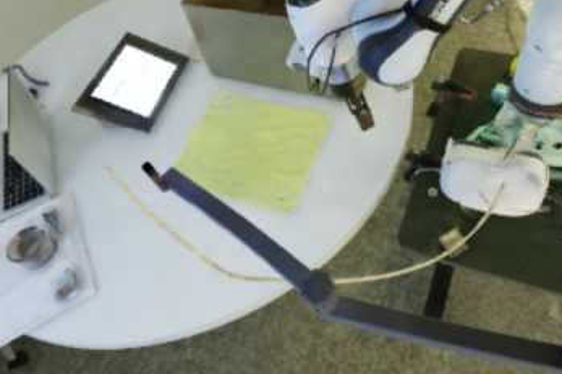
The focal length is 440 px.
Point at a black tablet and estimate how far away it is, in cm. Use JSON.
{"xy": [138, 102], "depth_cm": 123.7}
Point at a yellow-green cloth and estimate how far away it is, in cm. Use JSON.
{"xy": [245, 153], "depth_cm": 113.2}
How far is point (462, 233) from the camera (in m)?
0.880
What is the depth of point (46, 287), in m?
0.968
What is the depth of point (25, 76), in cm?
140.6
